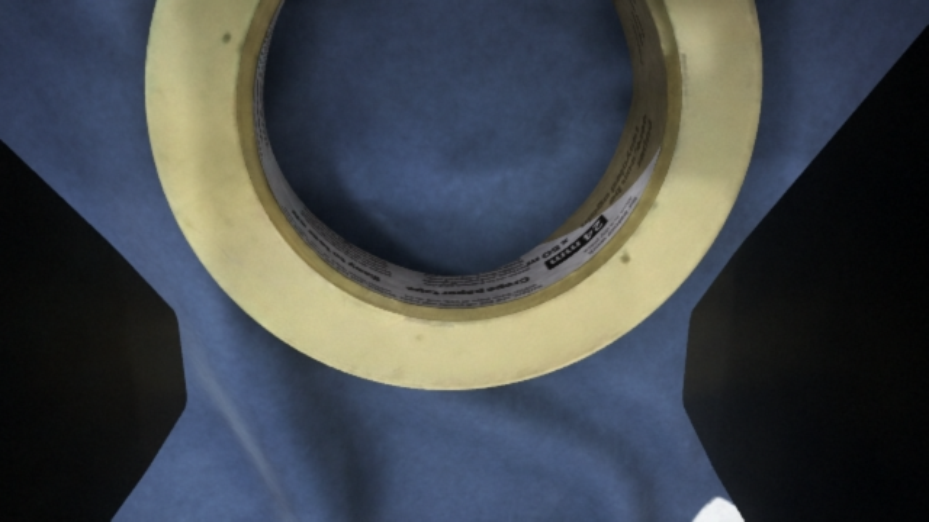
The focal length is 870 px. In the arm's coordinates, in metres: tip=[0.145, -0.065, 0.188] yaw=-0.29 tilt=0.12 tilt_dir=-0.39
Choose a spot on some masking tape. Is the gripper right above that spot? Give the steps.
Masking tape: at (711, 99)
Going straight down, the gripper lands at: (395, 160)
Gap right in the image ~ 0.059 m
Gap up in the image ~ 0.016 m
Image right, in the arm's axes = (cos(yaw), sin(yaw)) = (cos(-0.29), sin(-0.29)) = (0.958, -0.286)
Image up, in the arm's axes = (-sin(yaw), cos(yaw)) = (0.286, 0.958)
Move = gap right * image right + gap up * image up = 0.059 * (0.958, -0.286) + 0.016 * (0.286, 0.958) = (0.061, -0.002) m
Target = tip + move = (0.145, -0.065) + (0.061, -0.002) = (0.206, -0.067) m
Distance to move = sqrt(0.061**2 + (-0.002)**2) = 0.061 m
Lined up (within 0.02 m)? 0.061 >= 0.02, so no
